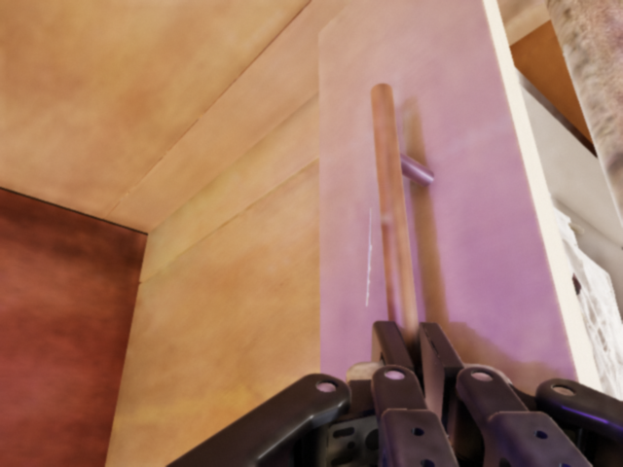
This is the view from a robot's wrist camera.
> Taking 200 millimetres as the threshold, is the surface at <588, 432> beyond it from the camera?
Nope.
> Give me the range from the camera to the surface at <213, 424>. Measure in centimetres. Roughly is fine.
About 49 centimetres.
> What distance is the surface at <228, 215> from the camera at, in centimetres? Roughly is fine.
About 61 centimetres.
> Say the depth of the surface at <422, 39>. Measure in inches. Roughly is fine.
About 10 inches.
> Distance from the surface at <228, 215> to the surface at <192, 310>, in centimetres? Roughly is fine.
About 13 centimetres.
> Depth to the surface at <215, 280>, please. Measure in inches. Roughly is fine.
About 23 inches.
